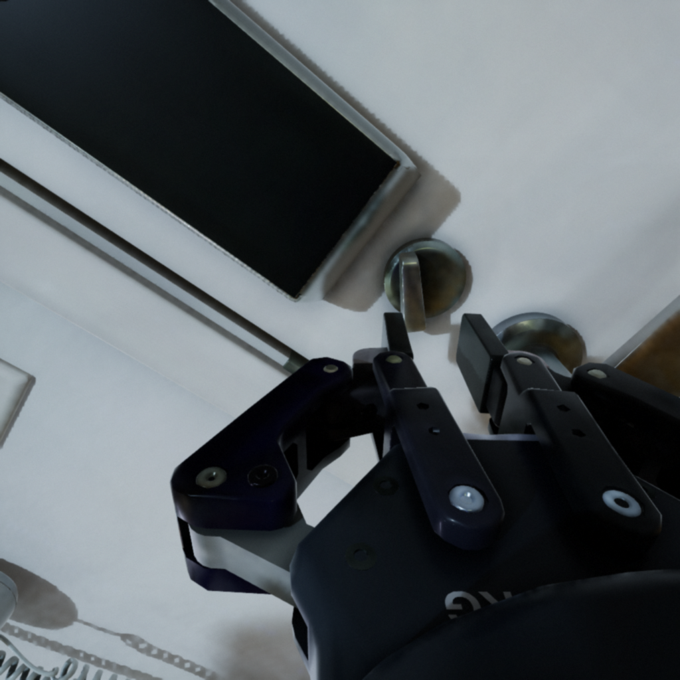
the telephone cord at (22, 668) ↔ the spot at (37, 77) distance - 388 mm
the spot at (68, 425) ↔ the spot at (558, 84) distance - 288 mm
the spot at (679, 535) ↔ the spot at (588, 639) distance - 56 mm
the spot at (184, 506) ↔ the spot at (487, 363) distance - 96 mm
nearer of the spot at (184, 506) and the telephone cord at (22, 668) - The spot at (184, 506)
